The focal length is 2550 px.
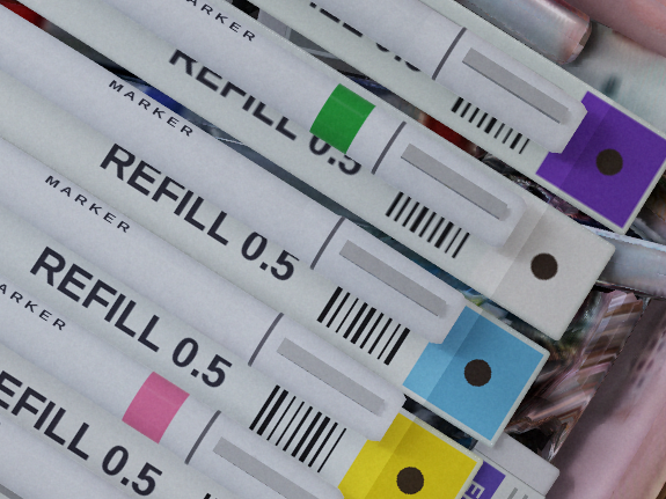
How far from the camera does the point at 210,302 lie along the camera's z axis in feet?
1.857

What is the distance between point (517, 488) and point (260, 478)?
62mm

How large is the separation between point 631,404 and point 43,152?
5.77 inches

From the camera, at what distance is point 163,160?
573mm

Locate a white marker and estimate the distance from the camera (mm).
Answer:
(127, 386), 563 mm

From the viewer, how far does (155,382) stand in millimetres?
565

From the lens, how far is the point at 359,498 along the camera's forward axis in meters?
0.575

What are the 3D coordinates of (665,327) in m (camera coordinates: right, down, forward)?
(0.077, 0.018, 0.594)

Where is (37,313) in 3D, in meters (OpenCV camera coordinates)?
(-0.065, 0.014, 0.565)

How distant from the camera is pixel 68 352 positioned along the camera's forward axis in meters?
0.563

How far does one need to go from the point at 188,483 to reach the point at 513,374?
0.078 metres

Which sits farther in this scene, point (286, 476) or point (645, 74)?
point (645, 74)

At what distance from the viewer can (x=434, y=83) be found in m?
0.590

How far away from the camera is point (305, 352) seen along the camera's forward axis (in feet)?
1.848

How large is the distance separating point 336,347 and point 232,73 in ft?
0.218

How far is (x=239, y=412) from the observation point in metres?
0.577
